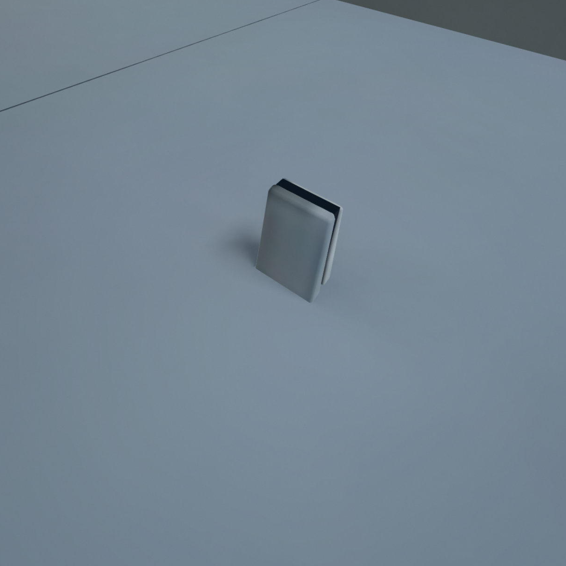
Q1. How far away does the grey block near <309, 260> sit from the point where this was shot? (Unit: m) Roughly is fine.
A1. 0.12 m.

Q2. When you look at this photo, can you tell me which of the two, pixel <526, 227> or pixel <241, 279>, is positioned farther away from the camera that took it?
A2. Pixel <526, 227>.

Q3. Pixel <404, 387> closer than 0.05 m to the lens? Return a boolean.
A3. False

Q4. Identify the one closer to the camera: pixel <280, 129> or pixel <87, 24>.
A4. Pixel <280, 129>.

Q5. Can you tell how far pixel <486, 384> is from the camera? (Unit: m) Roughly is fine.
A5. 0.13 m.

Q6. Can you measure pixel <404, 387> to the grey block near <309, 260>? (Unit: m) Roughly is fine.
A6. 0.08 m.

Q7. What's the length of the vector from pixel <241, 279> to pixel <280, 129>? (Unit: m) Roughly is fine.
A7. 0.18 m.

